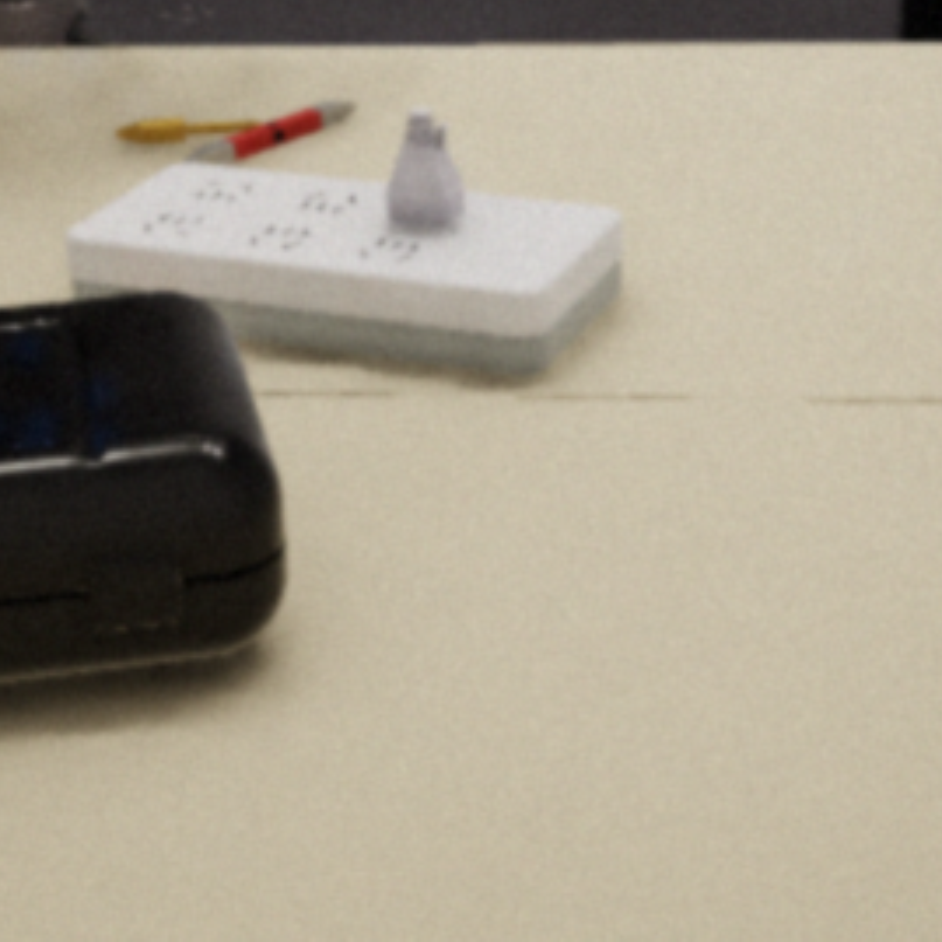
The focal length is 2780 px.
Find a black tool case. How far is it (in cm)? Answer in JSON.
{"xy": [75, 456], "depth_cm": 70.7}
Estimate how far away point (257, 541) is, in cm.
71.2
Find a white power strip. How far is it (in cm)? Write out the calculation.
Location: (197, 225)
Endpoints: (66, 238), (619, 297)
Span in the image = sqrt((619 - 66)^2 + (297 - 238)^2) = 556 px
True span ≈ 19.1 cm
Depth = focal length * true span / span in the image = 2780 * 19.1 / 556 = 95.5 cm
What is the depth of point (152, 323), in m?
0.786
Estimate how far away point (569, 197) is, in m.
1.063
